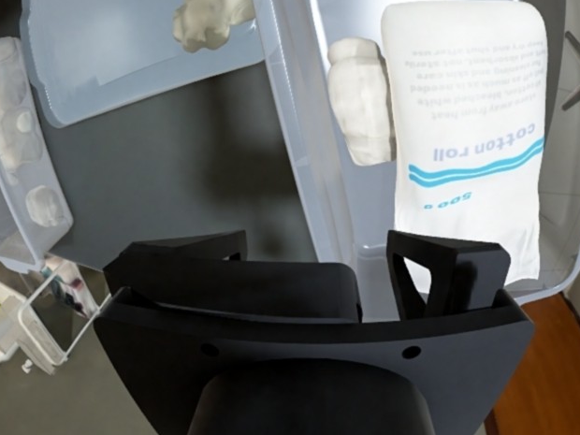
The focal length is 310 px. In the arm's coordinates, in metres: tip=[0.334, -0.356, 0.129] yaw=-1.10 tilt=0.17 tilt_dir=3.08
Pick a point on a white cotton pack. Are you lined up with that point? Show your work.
White cotton pack: pixel (482, 152)
Where the gripper would land: (332, 144)
Offset right in the picture: about 0.127 m
Offset up in the picture: about 0.017 m (measured in the arm's xy plane; from this camera angle, the point appears below the landing spot)
Picture right, in the arm's axes = (cos(yaw), sin(yaw)) = (cos(-1.10), sin(-1.10)) = (0.454, -0.891)
Picture up, in the arm's axes = (-sin(yaw), cos(yaw)) = (0.891, 0.454)
Move = offset right * picture right + offset up * picture up = 0.127 * (0.454, -0.891) + 0.017 * (0.891, 0.454) = (0.073, -0.105) m
New position = tip + move = (0.334, -0.356) + (0.073, -0.105) = (0.407, -0.461) m
Length of the move = sqrt(0.073^2 + (-0.105)^2) = 0.128 m
Lined up (within 0.02 m)? 0.128 >= 0.02, so no
